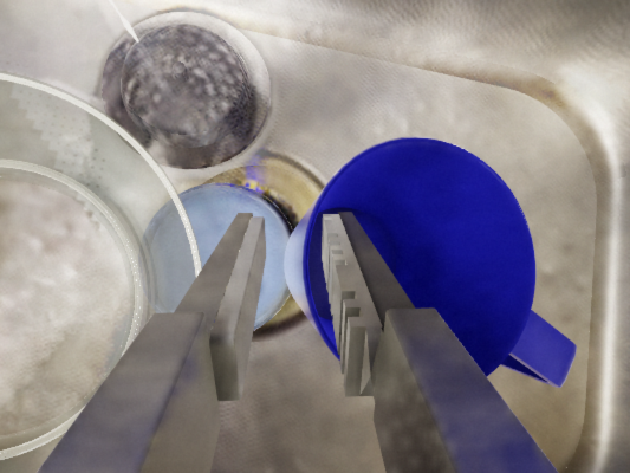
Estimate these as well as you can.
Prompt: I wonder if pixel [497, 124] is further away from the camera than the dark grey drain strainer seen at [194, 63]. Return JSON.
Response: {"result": true}

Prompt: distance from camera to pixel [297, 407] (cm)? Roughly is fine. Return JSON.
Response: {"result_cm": 17}

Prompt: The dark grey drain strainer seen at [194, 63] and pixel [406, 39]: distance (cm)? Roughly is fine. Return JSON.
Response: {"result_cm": 12}

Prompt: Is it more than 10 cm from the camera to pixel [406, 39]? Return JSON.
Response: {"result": true}

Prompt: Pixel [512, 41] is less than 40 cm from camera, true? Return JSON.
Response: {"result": true}

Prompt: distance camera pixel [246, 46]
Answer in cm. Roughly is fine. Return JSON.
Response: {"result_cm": 18}

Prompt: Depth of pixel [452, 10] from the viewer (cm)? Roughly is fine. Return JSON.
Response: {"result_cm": 18}

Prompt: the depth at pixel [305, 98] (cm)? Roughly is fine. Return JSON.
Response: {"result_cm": 19}

